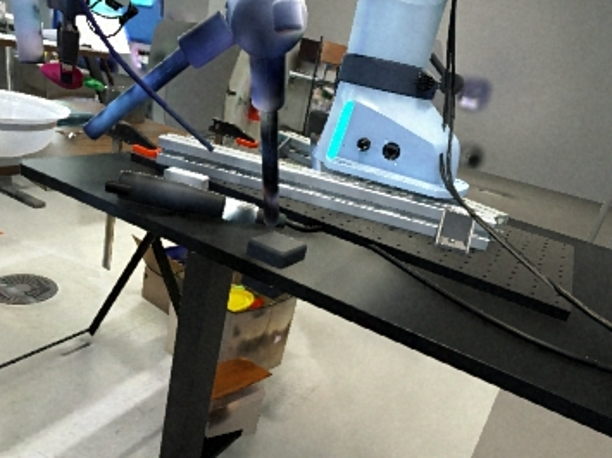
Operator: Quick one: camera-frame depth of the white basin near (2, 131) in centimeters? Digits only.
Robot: 69.6
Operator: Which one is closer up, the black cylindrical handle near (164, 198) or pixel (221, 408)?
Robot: black cylindrical handle near (164, 198)
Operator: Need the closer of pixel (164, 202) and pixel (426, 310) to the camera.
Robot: pixel (426, 310)
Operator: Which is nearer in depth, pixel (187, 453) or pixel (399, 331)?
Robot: pixel (399, 331)
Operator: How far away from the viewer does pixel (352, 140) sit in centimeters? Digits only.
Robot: 68.1
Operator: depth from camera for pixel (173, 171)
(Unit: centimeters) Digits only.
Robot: 64.3
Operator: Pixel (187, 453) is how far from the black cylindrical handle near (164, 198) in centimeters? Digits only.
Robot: 69.6
